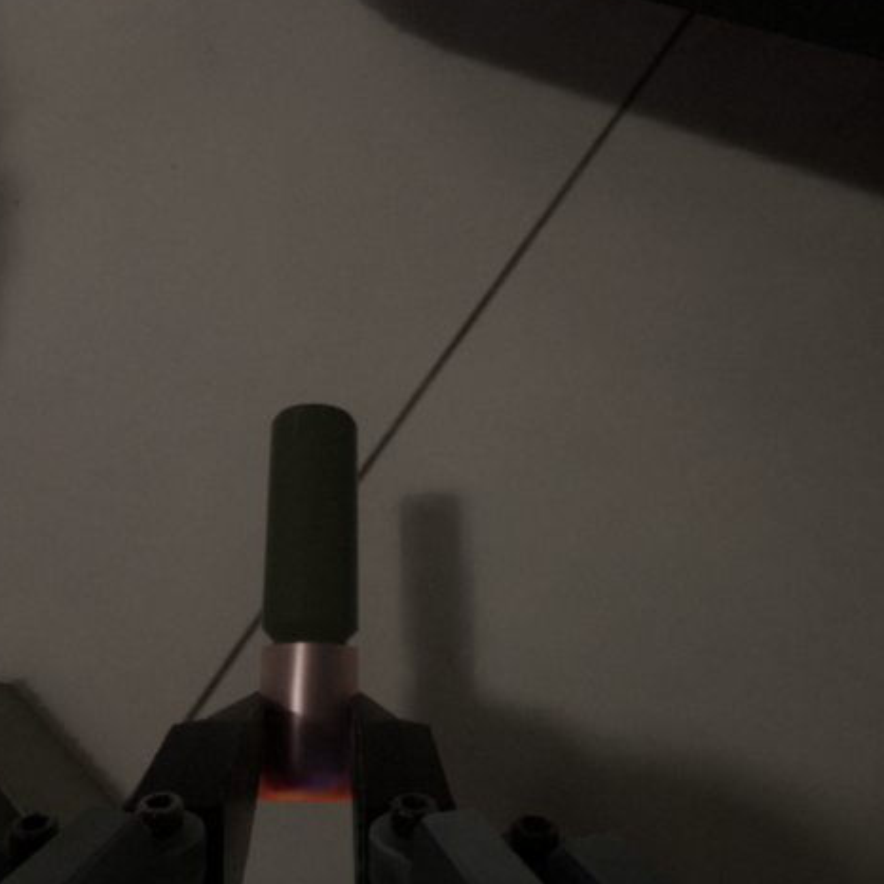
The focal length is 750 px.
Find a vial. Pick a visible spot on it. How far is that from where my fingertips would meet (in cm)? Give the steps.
Where the fingertips would meet: pixel (309, 705), depth ≈ 15.2 cm
Vial: pixel (312, 685), depth ≈ 13.8 cm
Ahead = object depth - fingertip depth = 13.8 - 15.2 = -1.4 cm
Right of the fingertips ≈ 0.1 cm
Down from the fingertips ≈ -0.9 cm
Distance = sqrt(ahead^2 + right^2 + down^2) = sqrt((-1.4)^2 + 0.1^2 + (-0.9)^2) = 1.7 cm
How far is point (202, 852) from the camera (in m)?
0.08
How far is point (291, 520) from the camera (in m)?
0.15
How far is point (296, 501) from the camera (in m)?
0.15
